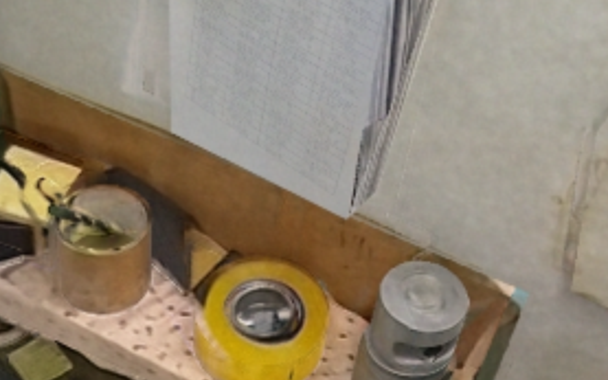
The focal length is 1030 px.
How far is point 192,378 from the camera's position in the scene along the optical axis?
1.018 meters

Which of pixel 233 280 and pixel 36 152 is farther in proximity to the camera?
pixel 36 152

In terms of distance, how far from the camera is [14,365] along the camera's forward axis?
1181 millimetres

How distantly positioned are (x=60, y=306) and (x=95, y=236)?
3.15 inches

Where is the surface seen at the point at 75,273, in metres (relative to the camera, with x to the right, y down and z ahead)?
(-0.219, 0.080, 1.020)

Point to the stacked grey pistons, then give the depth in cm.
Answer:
[422,319], 87.1 cm

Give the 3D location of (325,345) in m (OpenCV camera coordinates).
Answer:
(0.023, 0.160, 1.059)

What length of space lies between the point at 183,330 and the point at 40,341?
0.227 m

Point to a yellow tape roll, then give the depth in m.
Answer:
[282, 341], 0.993 m

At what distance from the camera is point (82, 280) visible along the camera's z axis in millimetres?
1023

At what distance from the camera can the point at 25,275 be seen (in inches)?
42.75

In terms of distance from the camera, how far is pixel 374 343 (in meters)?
0.917

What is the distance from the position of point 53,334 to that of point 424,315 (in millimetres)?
403

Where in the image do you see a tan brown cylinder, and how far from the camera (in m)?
(108, 277), 1.017 m

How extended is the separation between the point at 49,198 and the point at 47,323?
12.6 centimetres

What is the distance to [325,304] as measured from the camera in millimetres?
1030

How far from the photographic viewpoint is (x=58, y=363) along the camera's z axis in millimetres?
1179

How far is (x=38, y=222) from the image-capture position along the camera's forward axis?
41.28 inches

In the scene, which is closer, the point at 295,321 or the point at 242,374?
the point at 242,374
